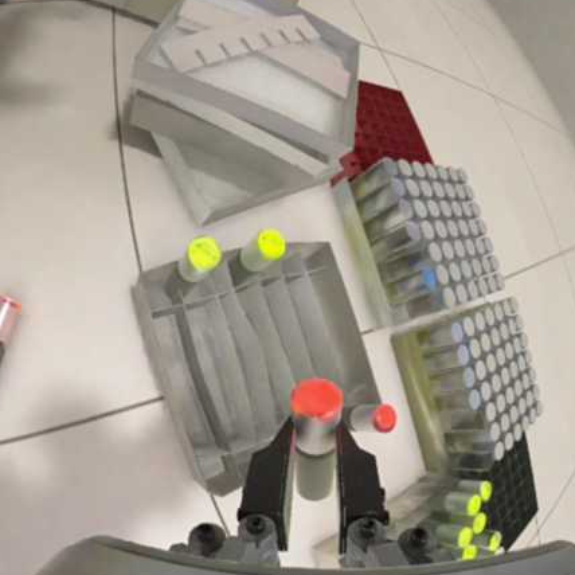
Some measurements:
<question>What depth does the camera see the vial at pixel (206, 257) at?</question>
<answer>about 8.1 inches</answer>
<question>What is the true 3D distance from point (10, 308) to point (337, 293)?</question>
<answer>about 9.5 inches</answer>
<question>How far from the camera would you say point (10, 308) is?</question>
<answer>about 7.7 inches</answer>
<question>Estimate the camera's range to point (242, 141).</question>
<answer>about 10.2 inches</answer>
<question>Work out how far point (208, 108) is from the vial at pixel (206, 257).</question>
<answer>about 4.2 inches</answer>
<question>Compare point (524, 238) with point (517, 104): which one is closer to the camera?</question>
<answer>point (524, 238)</answer>
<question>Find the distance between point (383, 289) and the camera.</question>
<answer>about 13.2 inches</answer>
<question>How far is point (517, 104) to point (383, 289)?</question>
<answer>about 35.4 inches</answer>
